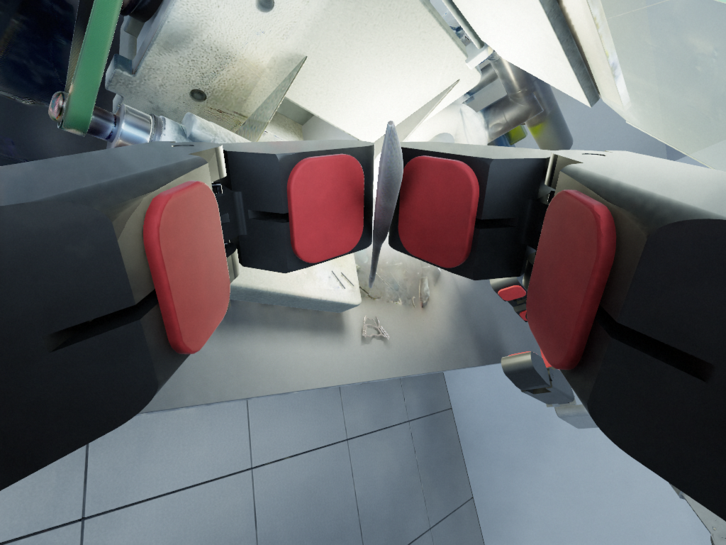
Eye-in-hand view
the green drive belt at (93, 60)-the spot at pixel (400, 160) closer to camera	The spot at pixel (400, 160)
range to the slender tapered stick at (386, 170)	10.1 centimetres
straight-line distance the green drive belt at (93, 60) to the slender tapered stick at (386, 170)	22.1 centimetres
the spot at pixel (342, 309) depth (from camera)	49.6 centimetres
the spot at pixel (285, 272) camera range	12.0 centimetres
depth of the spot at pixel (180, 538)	88.0 centimetres
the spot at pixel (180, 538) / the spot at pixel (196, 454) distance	18.2 centimetres
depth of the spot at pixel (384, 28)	30.0 centimetres
